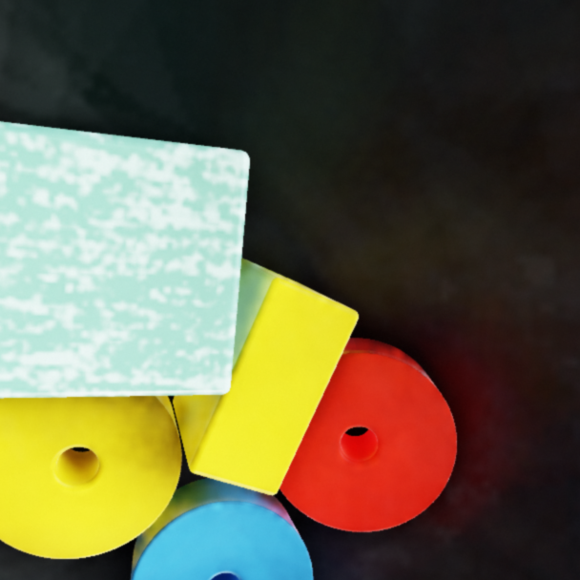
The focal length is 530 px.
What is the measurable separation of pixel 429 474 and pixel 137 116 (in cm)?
8.2

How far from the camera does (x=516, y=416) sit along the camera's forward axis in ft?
0.328

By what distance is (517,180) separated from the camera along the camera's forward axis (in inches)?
3.31

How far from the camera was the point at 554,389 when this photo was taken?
9.4cm

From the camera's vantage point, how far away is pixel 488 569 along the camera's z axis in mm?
101

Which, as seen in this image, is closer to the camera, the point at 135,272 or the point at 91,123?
the point at 135,272

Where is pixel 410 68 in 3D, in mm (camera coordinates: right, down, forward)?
(17, -32, 80)

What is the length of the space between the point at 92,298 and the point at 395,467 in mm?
63

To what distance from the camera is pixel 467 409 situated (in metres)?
0.106

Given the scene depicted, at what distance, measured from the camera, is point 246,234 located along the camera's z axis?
10.2 cm

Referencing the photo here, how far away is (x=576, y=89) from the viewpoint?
70 millimetres

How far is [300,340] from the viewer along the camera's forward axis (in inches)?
3.08

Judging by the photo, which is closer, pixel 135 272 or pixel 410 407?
pixel 135 272

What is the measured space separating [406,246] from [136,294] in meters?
0.056

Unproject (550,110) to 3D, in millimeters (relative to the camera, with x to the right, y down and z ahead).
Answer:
(35, -24, 74)

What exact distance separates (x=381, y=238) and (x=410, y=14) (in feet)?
0.132

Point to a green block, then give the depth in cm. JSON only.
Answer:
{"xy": [145, 263], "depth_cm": 6.5}
